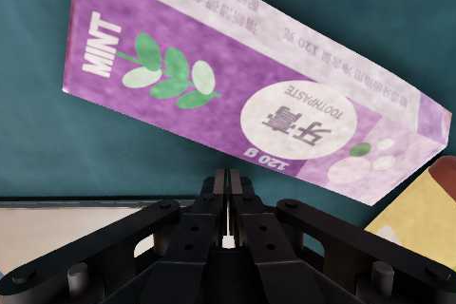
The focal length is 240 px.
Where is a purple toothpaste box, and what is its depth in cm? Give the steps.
Location: (222, 87)
Opposite edges: (203, 144), (283, 12)
Size in the image = √((283 - 203)² + (144 - 12)²) = 154 px
Physical size ≈ 6.8 cm
Depth = focal length × physical size / size in the image = 240 × 6.8 / 154 = 10.6 cm
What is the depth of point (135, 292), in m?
0.062
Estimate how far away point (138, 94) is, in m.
0.105
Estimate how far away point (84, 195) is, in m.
0.174
